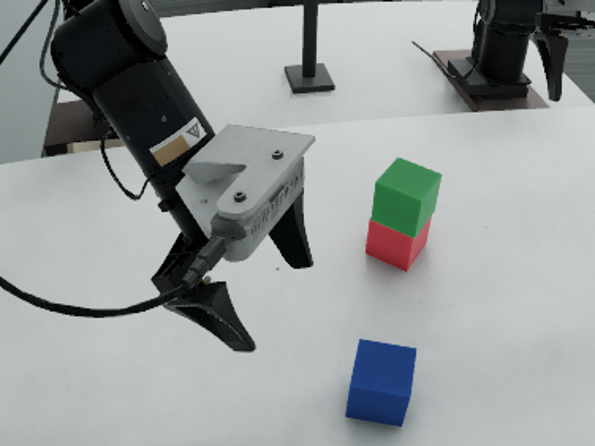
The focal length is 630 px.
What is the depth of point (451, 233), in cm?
69.4
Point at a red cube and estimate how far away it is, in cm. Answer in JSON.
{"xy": [397, 249], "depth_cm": 63.6}
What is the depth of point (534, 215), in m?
0.72
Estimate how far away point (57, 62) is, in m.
0.38
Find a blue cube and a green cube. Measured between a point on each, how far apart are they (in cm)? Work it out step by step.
Blue cube: at (378, 377), depth ≈ 49.8 cm
Green cube: at (405, 212), depth ≈ 59.9 cm
Difference in the image plane ≈ 14.4 cm
Depth difference = 59.9 − 49.8 = 10.1 cm
Total distance = √(difference in the image plane² + depth difference²) = √(14.4² + 10.1²) = 17.6 cm
